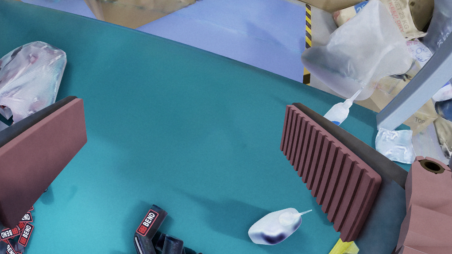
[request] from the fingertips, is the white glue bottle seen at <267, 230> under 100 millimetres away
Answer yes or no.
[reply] no
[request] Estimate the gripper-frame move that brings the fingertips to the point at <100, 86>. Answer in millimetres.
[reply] 150 millimetres left, 51 millimetres down and 288 millimetres forward
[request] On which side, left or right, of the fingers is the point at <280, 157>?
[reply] right
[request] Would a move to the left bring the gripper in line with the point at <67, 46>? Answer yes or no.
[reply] yes
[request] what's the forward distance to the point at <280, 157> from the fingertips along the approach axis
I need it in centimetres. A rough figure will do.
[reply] around 21 centimetres
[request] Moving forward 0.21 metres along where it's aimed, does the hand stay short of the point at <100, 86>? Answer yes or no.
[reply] yes
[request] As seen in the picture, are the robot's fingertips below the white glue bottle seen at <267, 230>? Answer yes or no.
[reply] no
